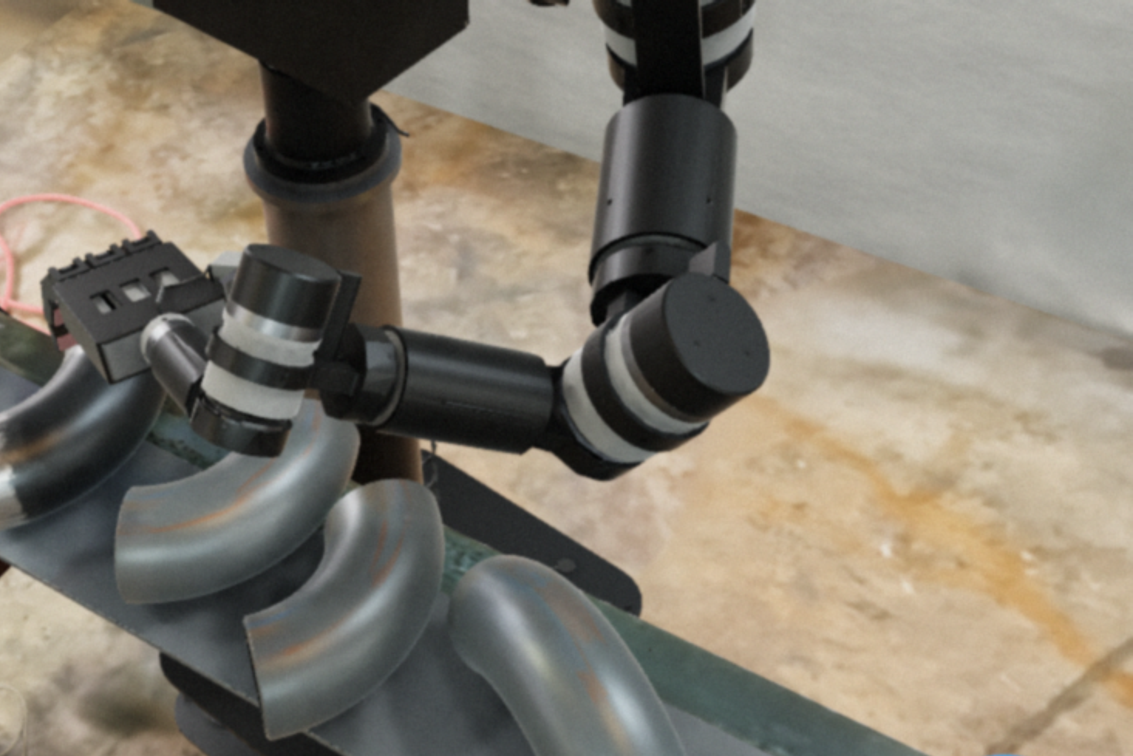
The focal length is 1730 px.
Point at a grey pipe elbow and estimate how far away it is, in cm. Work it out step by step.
Location: (319, 668)
Endpoints: (307, 581), (403, 658)
Size in pixels = sqrt((403 - 307)**2 + (658 - 581)**2) = 123 px
Physical size ~ 10.8 cm
Depth = focal length * physical size / size in pixels = 1730 * 10.8 / 123 = 151.9 cm
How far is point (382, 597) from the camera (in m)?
1.506
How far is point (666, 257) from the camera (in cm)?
127.1
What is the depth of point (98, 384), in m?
1.710
